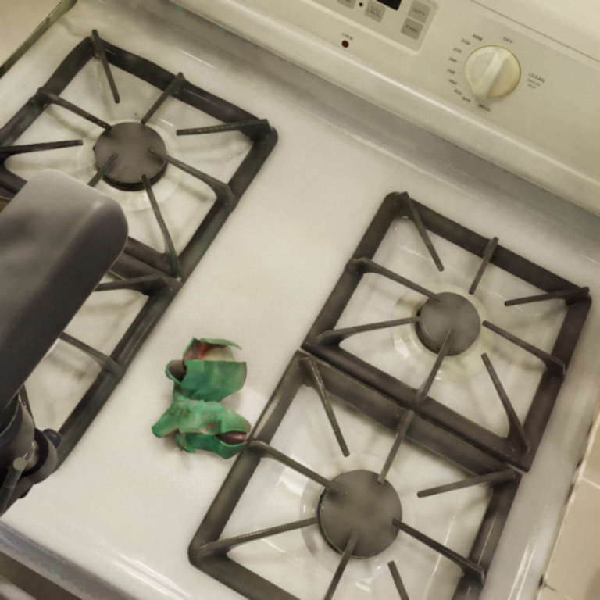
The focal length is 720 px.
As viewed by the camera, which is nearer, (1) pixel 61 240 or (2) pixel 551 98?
(1) pixel 61 240

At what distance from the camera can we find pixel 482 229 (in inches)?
33.00

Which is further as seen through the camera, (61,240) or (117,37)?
(117,37)

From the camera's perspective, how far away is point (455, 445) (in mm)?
719

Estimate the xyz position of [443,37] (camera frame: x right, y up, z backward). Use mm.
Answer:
(133, 243, -669)

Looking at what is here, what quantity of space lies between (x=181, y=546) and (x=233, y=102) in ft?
1.66

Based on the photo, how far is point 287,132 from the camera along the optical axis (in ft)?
2.81

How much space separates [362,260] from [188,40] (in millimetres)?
356

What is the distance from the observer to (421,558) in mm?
701

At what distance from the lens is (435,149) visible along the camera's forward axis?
0.84 m

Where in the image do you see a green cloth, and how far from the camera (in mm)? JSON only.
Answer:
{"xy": [202, 408], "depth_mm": 677}

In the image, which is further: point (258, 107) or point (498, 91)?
point (258, 107)

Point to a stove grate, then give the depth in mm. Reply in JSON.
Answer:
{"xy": [250, 583], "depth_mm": 641}

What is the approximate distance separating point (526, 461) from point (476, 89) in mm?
365

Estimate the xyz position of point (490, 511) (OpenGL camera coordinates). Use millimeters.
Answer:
(185, -205, -701)

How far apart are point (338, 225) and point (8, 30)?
1.471 ft

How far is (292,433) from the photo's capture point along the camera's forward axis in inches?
28.84

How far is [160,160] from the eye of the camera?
2.661 feet

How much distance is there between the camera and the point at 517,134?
0.70 m
